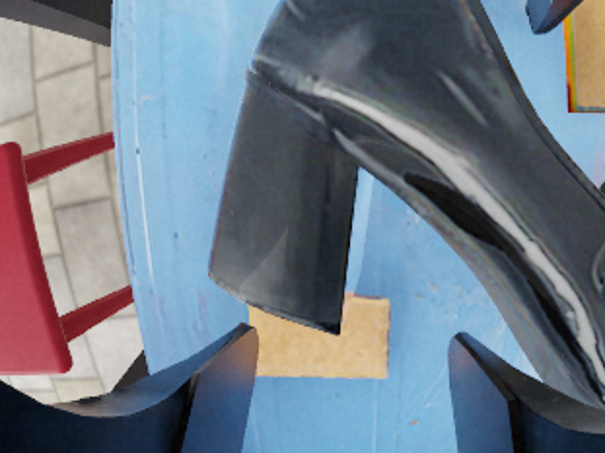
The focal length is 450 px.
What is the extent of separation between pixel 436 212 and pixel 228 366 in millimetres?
67

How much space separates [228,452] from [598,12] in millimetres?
197

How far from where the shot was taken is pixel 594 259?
0.084 meters

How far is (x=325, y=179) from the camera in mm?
104

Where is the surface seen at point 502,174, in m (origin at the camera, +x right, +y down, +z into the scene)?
(0.042, -0.012, 0.088)

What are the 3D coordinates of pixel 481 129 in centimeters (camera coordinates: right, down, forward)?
(3.7, -2.1, 8.7)

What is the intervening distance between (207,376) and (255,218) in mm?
41

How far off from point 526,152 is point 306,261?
0.191 ft

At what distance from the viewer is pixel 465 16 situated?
0.279 feet

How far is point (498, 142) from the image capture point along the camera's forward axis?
8.6cm

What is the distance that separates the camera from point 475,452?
9.9cm

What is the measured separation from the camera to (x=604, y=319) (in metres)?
0.085

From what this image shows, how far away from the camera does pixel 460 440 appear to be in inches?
4.57

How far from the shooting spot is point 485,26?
8.4 centimetres
